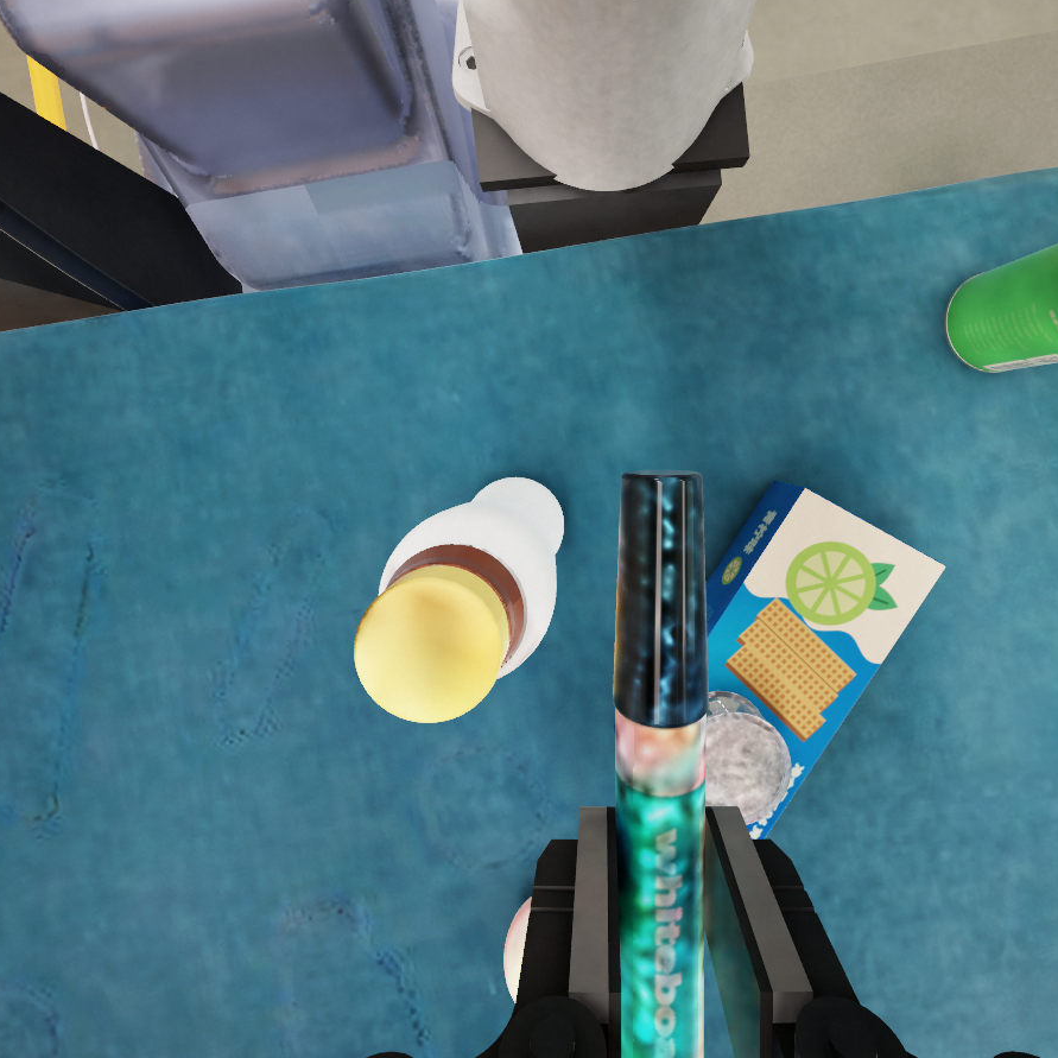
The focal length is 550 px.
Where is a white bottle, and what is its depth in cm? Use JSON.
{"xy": [530, 536], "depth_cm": 20.2}
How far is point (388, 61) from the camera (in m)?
0.41
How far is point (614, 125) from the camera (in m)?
0.30
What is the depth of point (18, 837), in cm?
35.5
